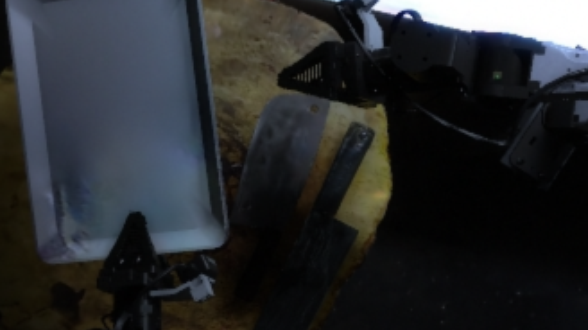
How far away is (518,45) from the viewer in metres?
0.927

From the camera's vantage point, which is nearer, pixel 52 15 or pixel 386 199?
pixel 52 15

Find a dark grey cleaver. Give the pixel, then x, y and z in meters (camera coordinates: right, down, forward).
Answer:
(316, 253), at (0.033, 0.132, 1.267)

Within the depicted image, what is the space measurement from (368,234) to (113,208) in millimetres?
412

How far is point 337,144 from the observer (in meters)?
1.291

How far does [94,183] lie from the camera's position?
3.480 feet

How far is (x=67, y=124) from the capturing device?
1066mm

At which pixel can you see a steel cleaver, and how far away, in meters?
(271, 149), 1.279 meters

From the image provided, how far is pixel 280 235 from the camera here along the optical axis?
125.7 centimetres

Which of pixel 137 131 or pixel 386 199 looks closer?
pixel 137 131

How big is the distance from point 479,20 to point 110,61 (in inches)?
22.62

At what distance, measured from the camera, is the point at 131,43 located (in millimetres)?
1046

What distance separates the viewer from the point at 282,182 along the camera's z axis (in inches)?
50.09

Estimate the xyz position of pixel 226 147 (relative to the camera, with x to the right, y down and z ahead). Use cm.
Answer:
(-10.2, -2.6, 128.2)

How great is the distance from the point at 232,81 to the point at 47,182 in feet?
1.137

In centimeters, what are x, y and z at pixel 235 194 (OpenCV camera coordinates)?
(-8.8, 4.5, 127.8)

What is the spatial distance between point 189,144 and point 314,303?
1.210 ft

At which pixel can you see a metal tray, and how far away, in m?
[121, 95], 1.051 m

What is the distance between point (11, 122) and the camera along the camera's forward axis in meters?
1.278

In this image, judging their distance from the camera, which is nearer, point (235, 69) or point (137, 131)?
point (137, 131)
